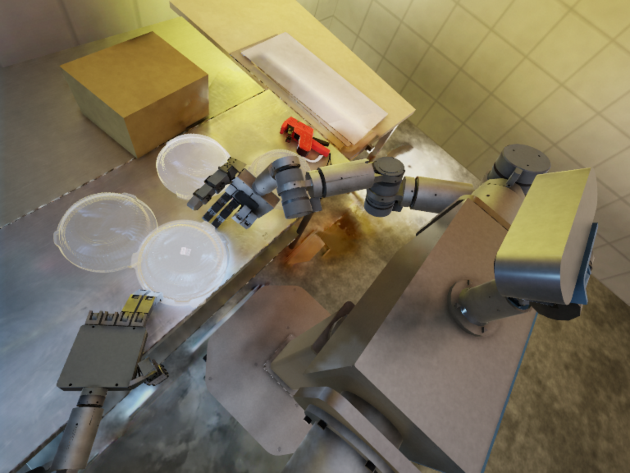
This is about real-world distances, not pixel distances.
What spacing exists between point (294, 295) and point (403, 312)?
3.554ft

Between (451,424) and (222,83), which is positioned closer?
(451,424)

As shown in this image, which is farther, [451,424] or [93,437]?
[93,437]

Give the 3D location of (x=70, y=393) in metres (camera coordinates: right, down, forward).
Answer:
(-0.565, 0.362, 0.704)

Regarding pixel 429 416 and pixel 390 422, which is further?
pixel 390 422

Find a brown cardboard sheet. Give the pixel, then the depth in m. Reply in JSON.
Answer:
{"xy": [314, 123], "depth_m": 1.341}

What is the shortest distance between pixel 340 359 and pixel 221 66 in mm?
1348

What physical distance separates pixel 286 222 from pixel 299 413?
758 mm

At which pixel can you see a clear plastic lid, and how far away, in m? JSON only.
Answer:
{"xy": [192, 251], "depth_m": 0.828}

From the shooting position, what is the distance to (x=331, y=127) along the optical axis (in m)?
1.353

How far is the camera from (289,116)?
1287 mm

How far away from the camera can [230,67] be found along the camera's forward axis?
1315 mm

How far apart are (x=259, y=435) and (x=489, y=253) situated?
1097 millimetres

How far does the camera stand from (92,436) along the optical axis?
0.542m

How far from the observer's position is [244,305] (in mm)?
1322

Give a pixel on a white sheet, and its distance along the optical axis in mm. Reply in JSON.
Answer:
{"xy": [295, 72], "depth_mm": 1435}

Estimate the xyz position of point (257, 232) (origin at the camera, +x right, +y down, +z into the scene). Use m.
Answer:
(-0.192, -0.012, 1.014)

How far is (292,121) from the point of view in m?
1.221

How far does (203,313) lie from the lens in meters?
1.448

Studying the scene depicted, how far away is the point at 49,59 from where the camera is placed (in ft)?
3.526

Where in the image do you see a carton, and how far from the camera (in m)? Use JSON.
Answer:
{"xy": [114, 94], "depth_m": 0.880}
